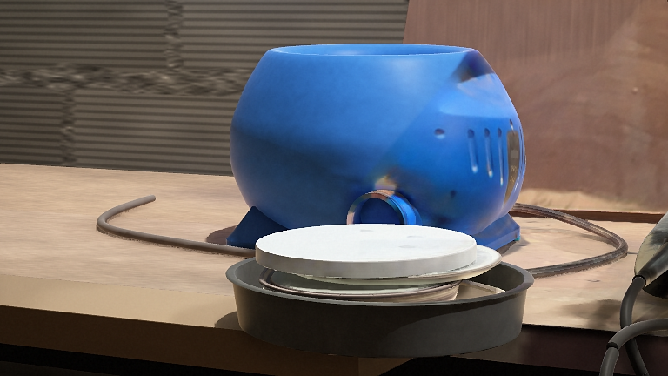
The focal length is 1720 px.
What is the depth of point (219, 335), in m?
1.149
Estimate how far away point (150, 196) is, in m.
1.734
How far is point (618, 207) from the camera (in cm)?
157.2
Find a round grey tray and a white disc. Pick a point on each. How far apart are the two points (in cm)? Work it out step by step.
Round grey tray: at (347, 319), depth ~ 105.3 cm
White disc: at (370, 260), depth ~ 107.7 cm
Gap across the image ~ 3.8 cm
Depth gap = 107.7 - 105.3 = 2.4 cm
Total distance = sqrt(gap across the image**2 + depth gap**2) = sqrt(3.8**2 + 2.4**2) = 4.5 cm
